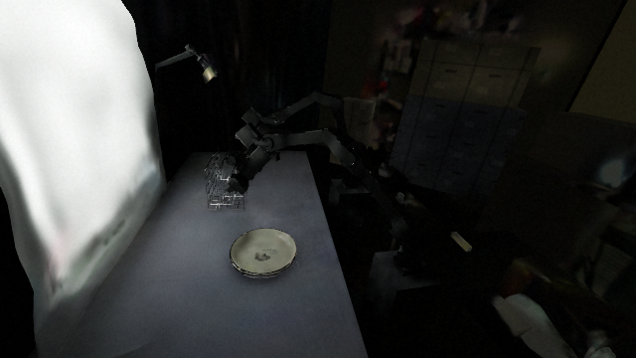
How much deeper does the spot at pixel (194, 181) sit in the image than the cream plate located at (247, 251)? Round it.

0.35 metres

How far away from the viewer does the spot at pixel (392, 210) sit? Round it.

0.66 metres

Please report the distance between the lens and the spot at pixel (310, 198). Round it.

1.02 metres

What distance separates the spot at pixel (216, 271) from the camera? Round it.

0.65 metres

